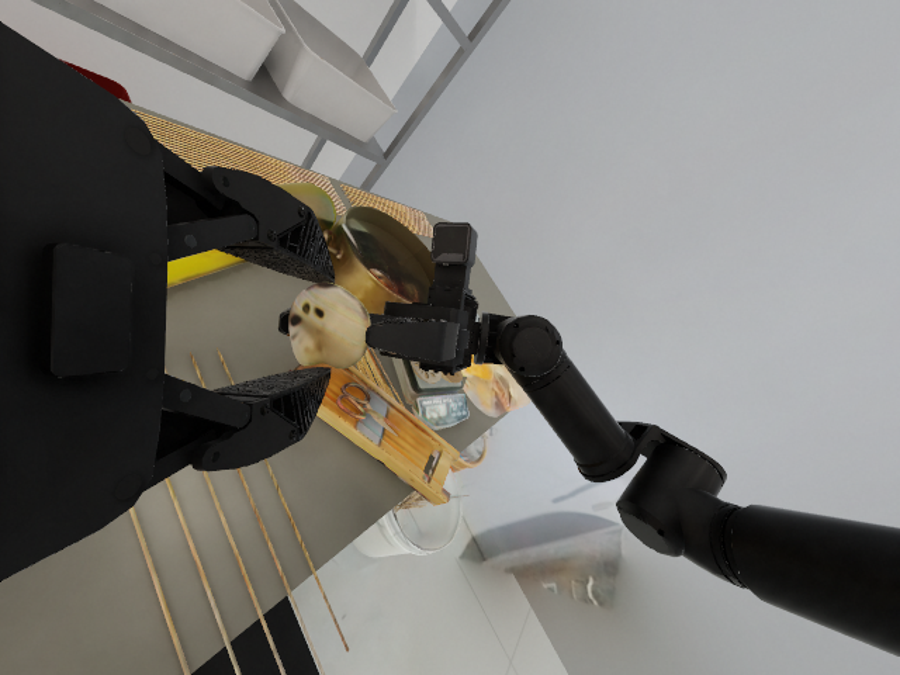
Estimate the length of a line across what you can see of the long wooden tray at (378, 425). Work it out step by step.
Actual size ≈ 9.3 cm
Edge pixels: (360, 448), (397, 402)
Apparent size = √((397 - 360)² + (448 - 402)²) = 59 px
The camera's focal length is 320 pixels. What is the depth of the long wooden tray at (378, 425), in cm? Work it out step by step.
Depth = focal length × actual size / apparent size = 320 × 9.3 / 59 = 50.4 cm
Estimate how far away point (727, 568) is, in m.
0.309
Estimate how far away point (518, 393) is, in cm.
95.8
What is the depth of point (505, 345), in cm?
38.1
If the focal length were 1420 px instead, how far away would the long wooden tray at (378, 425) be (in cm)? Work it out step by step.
Depth = focal length × actual size / apparent size = 1420 × 9.3 / 59 = 223.8 cm
